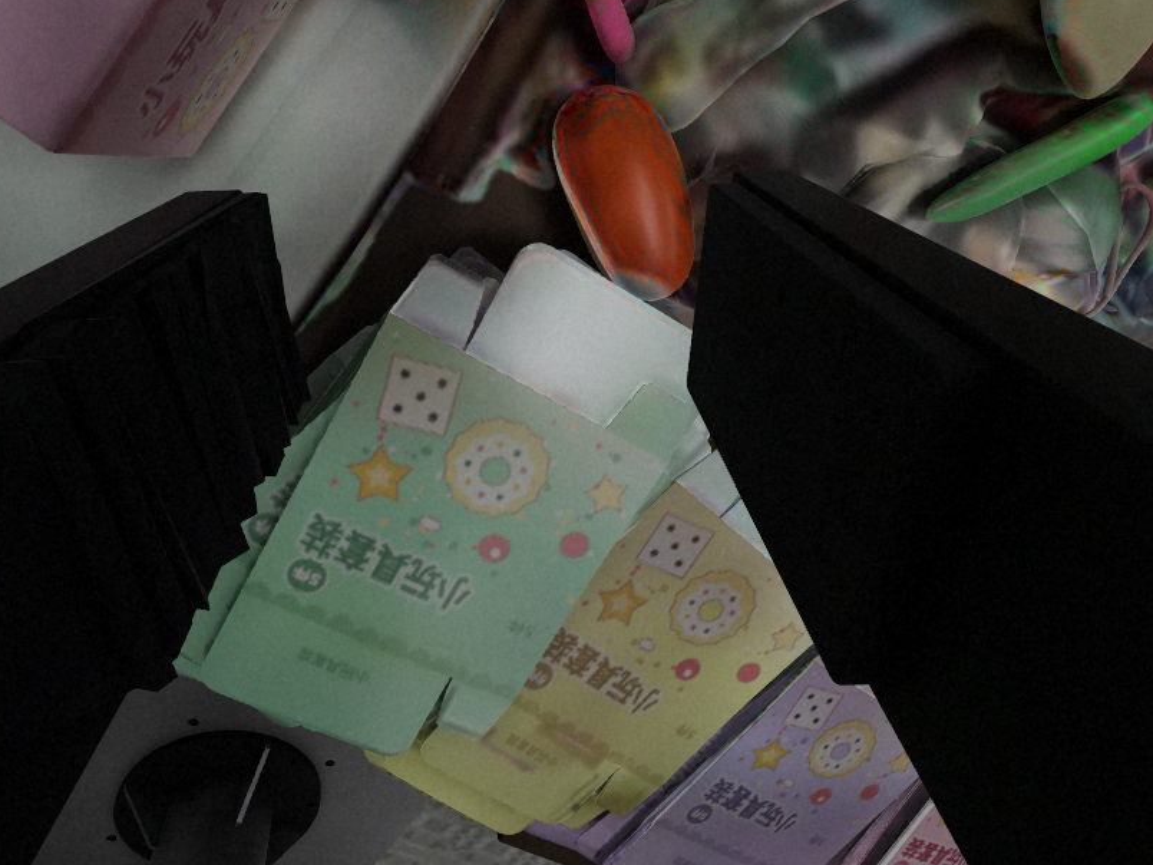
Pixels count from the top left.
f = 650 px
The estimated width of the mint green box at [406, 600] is 3.3 inches.
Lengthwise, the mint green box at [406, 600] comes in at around 5.8 inches.
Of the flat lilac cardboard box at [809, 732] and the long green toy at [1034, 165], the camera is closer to the long green toy.
